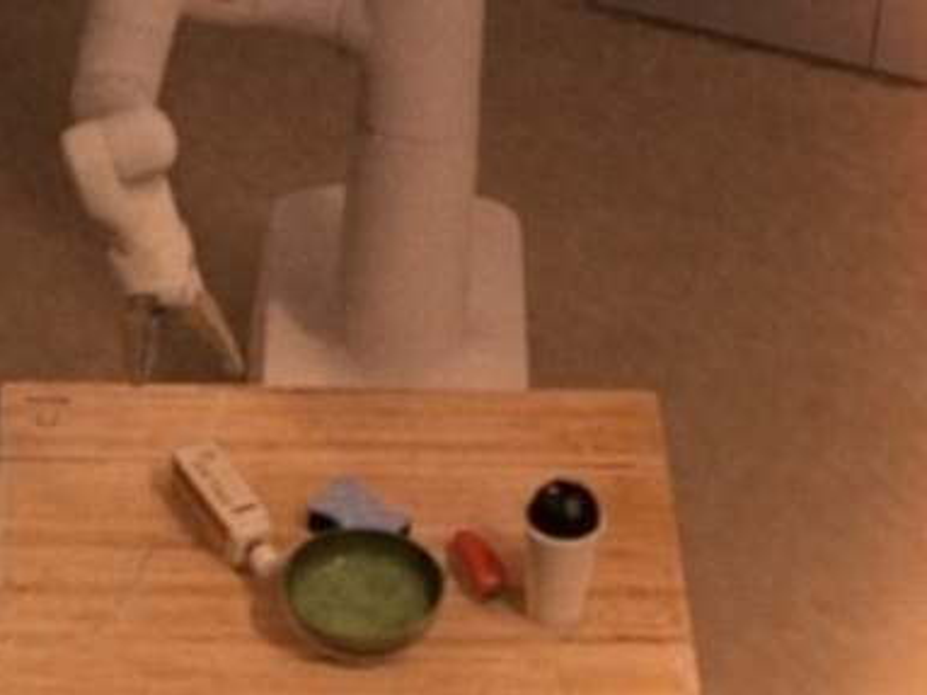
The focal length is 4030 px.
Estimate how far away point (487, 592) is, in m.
4.624
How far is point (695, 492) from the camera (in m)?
5.531
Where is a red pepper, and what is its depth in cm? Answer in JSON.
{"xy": [470, 553], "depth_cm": 465.7}
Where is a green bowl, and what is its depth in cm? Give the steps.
Location: (327, 599)
Endpoints: (281, 593), (445, 593)
Size in pixels = 445 - 281 = 164 px
True size ≈ 18.7 cm
Distance = focal length · true size / size in pixels = 4030 · 18.7 / 164 = 459.5 cm
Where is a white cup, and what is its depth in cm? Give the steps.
Location: (555, 577)
Endpoints: (525, 564), (590, 570)
Size in pixels = √((590 - 525)² + (570 - 564)²) = 65 px
True size ≈ 7.4 cm
Distance = focal length · true size / size in pixels = 4030 · 7.4 / 65 = 458.8 cm
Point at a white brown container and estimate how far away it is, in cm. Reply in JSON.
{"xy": [211, 473], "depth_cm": 471.8}
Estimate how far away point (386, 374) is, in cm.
519.5
